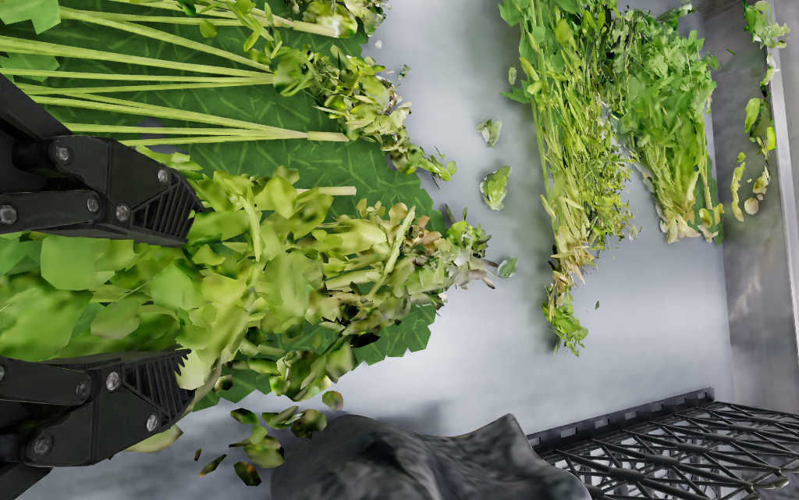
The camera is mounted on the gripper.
[INFO] lateral gap from the gripper to the leaf scraps seen at (489, 127) (cm; positive means right): +14.4
[INFO] planar gripper move to the black plastic lattice divider seen at (547, 451) (cm; use signs: + is right and down): +18.7, +10.9
[INFO] the spot at pixel (589, 326) distance from fingertips (cm): 32.0
[INFO] the spot at pixel (630, 80) left/right of gripper: right
[INFO] Gripper-view vertical move to the leaf scraps seen at (489, 127): up
[INFO] TCP correction for the spot at pixel (548, 89) (cm; positive means right and down): +18.3, -15.1
[INFO] up-down alignment to the spot at pixel (630, 80), tool frame (cm; count down as positive): -19.7
